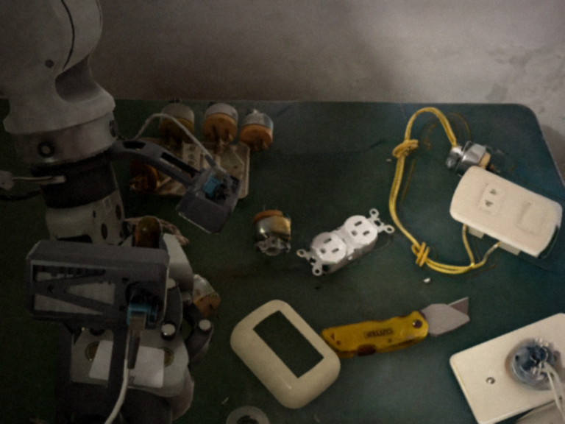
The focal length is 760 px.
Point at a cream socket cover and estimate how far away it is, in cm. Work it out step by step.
Location: (322, 378)
Opposite edges: (250, 313), (320, 392)
Apparent span = sqrt((320 - 250)^2 + (392 - 313)^2) = 106 px
Actual span ≈ 9.2 cm
Distance = focal length * actual span / apparent span = 760 * 9.2 / 106 = 66.0 cm
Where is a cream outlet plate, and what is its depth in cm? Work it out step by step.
Location: (526, 224)
Opposite edges: (454, 191), (556, 237)
Apparent span = sqrt((556 - 454)^2 + (237 - 191)^2) = 112 px
Actual span ≈ 11.0 cm
Distance = focal length * actual span / apparent span = 760 * 11.0 / 112 = 74.6 cm
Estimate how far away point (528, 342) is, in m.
0.65
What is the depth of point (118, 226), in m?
0.61
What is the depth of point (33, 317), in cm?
37.4
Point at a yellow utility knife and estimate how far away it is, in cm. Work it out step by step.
Location: (442, 324)
Opposite edges: (394, 317), (401, 348)
Apparent span = sqrt((401 - 394)^2 + (348 - 317)^2) = 32 px
Actual span ≈ 2.9 cm
Distance = focal length * actual span / apparent span = 760 * 2.9 / 32 = 68.9 cm
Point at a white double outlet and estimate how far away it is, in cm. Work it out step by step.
Location: (346, 240)
Opposite edges: (337, 227), (355, 259)
Apparent span = sqrt((355 - 337)^2 + (259 - 227)^2) = 37 px
Actual span ≈ 3.6 cm
Distance = focal length * actual span / apparent span = 760 * 3.6 / 37 = 73.9 cm
